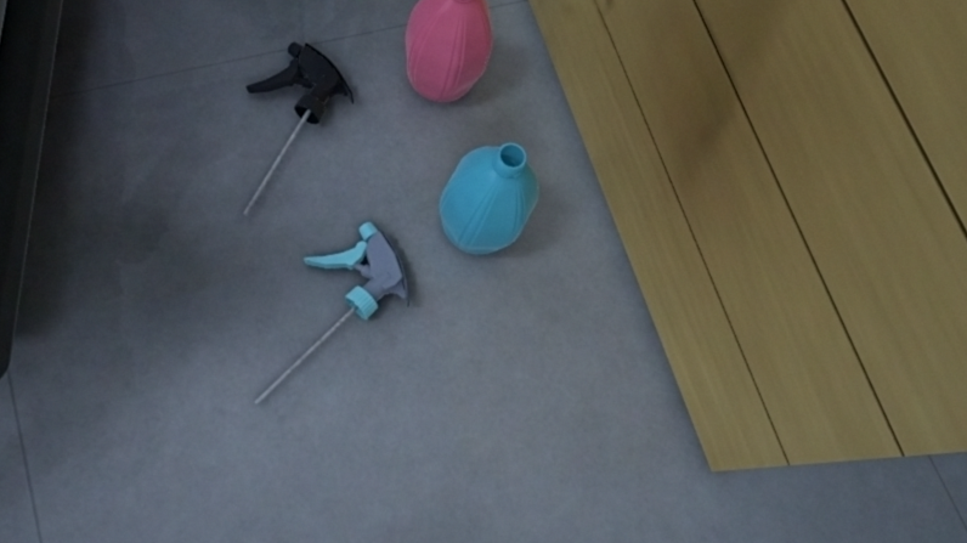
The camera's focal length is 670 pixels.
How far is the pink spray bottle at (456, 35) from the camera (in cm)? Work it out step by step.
Physical size ≈ 8.6 cm
Opposite edges: (406, 35), (491, 35)
Size in pixels = 491 - 406 = 85 px
Depth = focal length * physical size / size in pixels = 670 * 8.6 / 85 = 67.8 cm
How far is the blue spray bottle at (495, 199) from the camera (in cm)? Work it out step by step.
Physical size ≈ 7.6 cm
Opposite edges: (452, 177), (528, 217)
Size in pixels = sqrt((528 - 452)^2 + (217 - 177)^2) = 86 px
Depth = focal length * physical size / size in pixels = 670 * 7.6 / 86 = 59.2 cm
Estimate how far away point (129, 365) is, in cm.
59.2
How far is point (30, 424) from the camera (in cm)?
56.7
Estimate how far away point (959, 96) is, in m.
0.354
